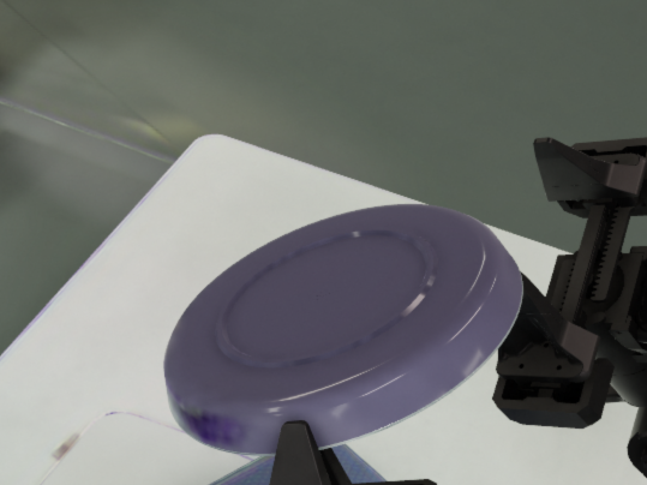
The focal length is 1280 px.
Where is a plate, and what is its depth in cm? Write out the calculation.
Pixel: (366, 335)
Edge pixels: (171, 413), (504, 247)
Span in pixels = √((504 − 171)² + (413 − 247)²) = 372 px
True span ≈ 17.1 cm
Distance = focal length × true span / span in pixels = 1280 × 17.1 / 372 = 58.8 cm
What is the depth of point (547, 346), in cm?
74.3
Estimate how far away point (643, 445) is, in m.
0.860
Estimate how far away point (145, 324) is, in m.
1.204
